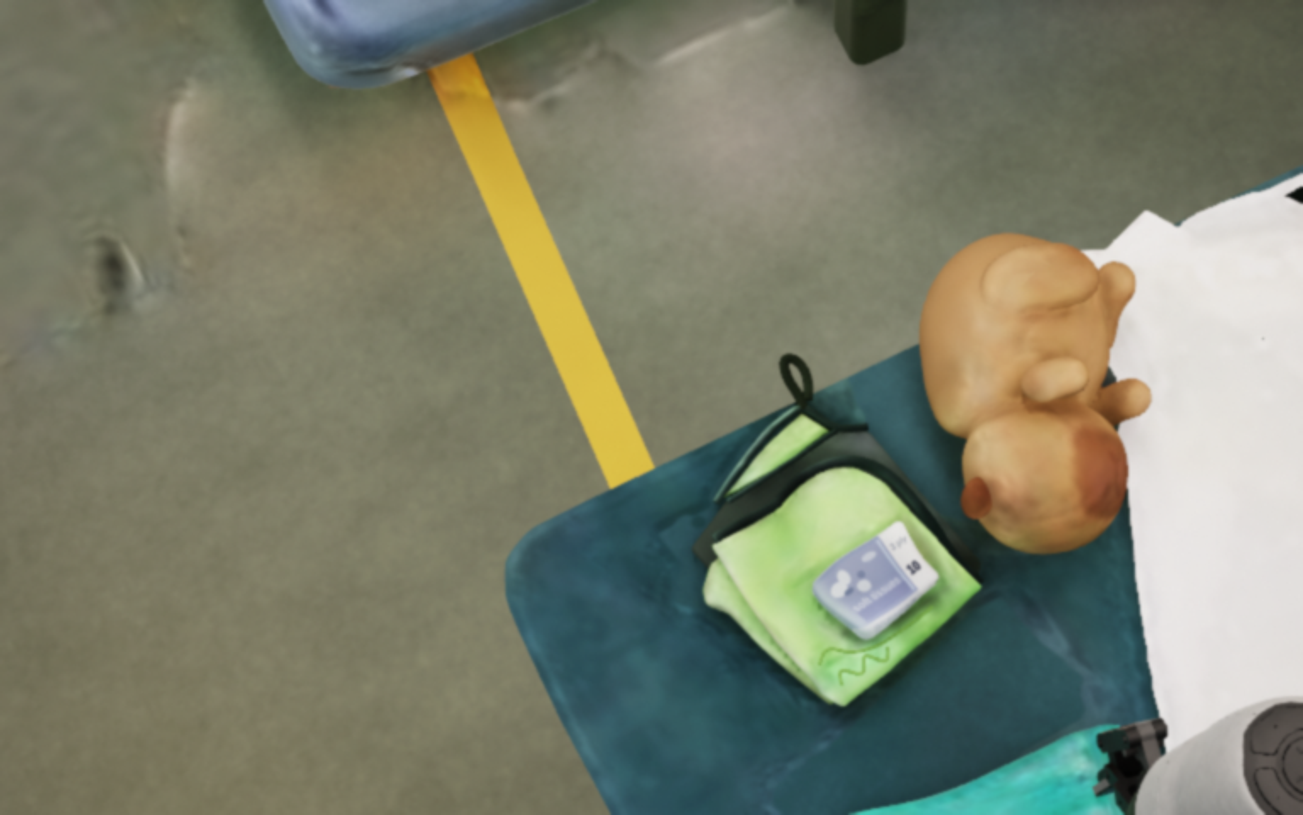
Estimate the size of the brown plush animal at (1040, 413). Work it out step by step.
True size: about 21.2 cm
Edge pixels: (1017, 234), (1059, 551)
Size in the image = sqrt((1059 - 1017)^2 + (551 - 234)^2) = 320 px
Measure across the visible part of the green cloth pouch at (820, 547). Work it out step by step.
True size: about 17.9 cm
Edge pixels: (736, 463), (917, 645)
Size in the image = sqrt((917 - 736)^2 + (645 - 463)^2) = 257 px
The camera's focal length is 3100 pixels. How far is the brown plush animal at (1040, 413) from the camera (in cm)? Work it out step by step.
Depth = focal length * true size / size in the image = 3100 * 21.2 / 320 = 205.4 cm
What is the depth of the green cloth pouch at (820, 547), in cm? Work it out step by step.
Depth = focal length * true size / size in the image = 3100 * 17.9 / 257 = 215.9 cm
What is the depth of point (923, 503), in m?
2.11
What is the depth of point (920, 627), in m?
2.07
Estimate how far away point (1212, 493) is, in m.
2.11
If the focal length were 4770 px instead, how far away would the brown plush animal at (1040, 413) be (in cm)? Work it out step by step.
Depth = focal length * true size / size in the image = 4770 * 21.2 / 320 = 316.0 cm
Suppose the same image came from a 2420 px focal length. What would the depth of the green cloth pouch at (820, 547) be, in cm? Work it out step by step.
Depth = focal length * true size / size in the image = 2420 * 17.9 / 257 = 168.6 cm
